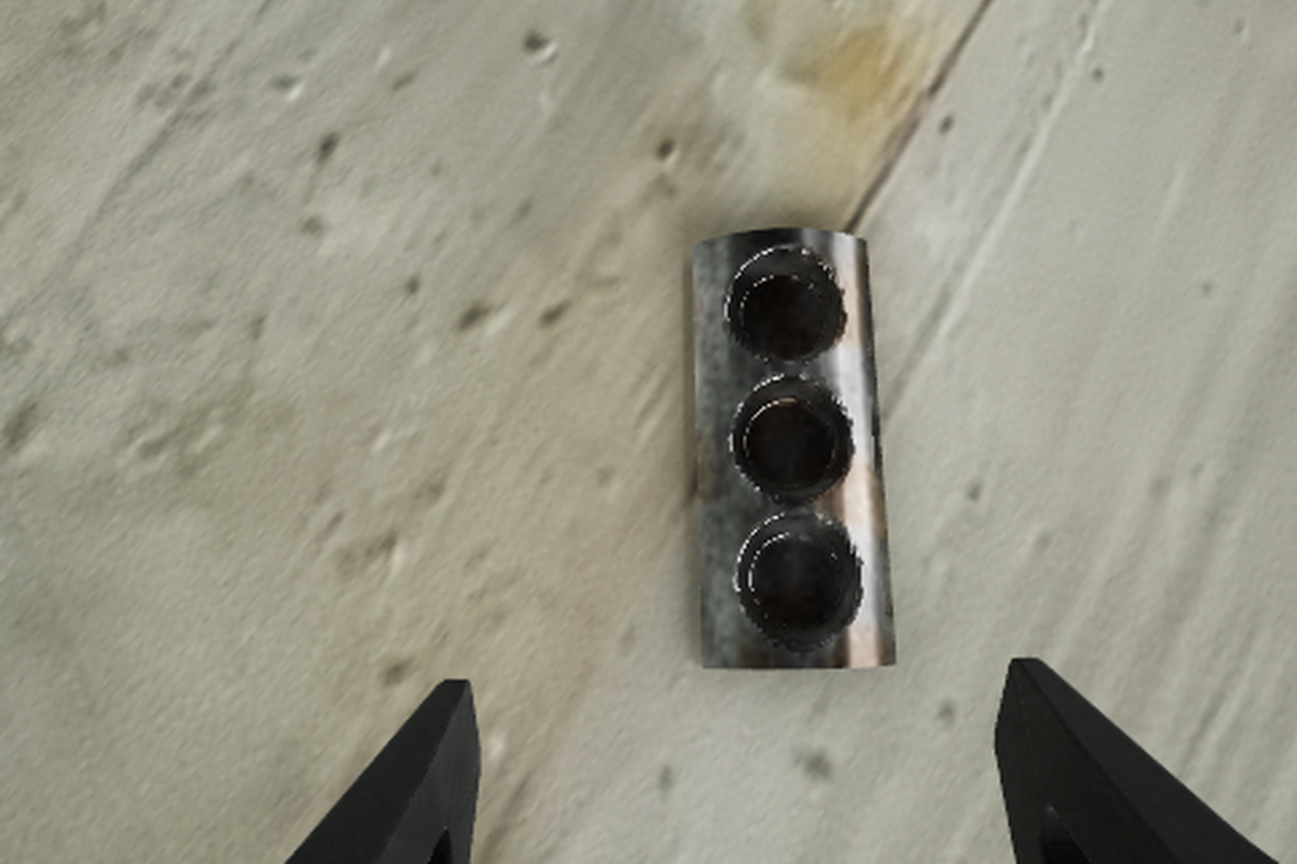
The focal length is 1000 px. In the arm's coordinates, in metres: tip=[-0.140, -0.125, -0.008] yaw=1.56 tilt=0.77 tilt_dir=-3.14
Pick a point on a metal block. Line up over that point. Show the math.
Metal block: at (798, 517)
Going straight down, the gripper lands at: (725, 673)
Error right in the picture ~ 0.013 m
Error up in the picture ~ 0.025 m
Picture right, in the arm's axes = (cos(yaw), sin(yaw)) = (cos(1.56), sin(1.56)) = (0.011, 1.000)
Picture up, in the arm's axes = (-sin(yaw), cos(yaw)) = (-1.000, 0.011)
Move = error right * picture right + error up * picture up = 0.013 * (0.011, 1.000) + 0.025 * (-1.000, 0.011) = (-0.025, 0.013) m
Target = tip + move = (-0.140, -0.125) + (-0.025, 0.013) = (-0.165, -0.112) m
Length of the move = sqrt((-0.025)**2 + 0.013**2) = 0.028 m
Lined up to begin with (within 0.02 m)? 0.028 >= 0.02, so no
